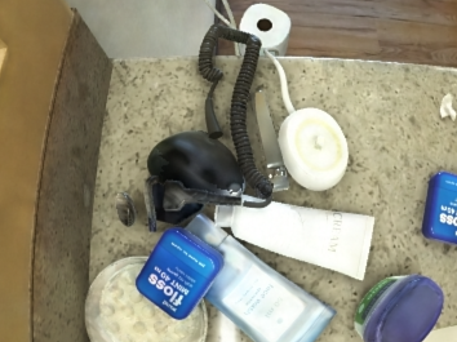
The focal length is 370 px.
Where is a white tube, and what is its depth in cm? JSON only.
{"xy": [279, 222], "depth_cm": 23.4}
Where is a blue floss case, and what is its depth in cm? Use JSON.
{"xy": [174, 271], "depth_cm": 21.5}
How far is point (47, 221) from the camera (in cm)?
19.3
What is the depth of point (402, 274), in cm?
25.1
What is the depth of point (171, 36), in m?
0.59
